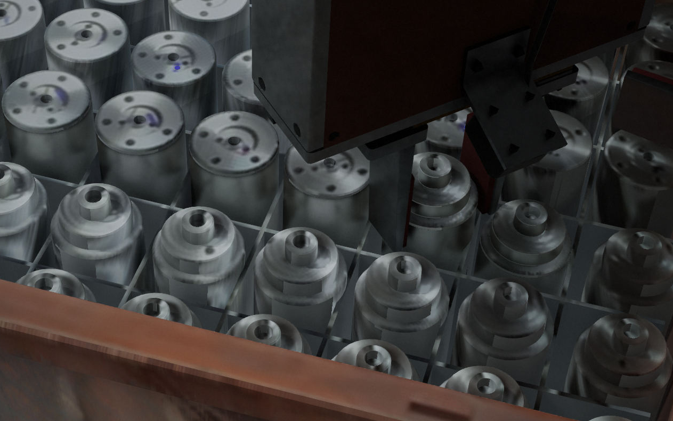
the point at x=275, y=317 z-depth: 0.55 m
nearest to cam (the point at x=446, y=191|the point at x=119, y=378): the point at x=119, y=378
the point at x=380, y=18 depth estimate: 0.46 m
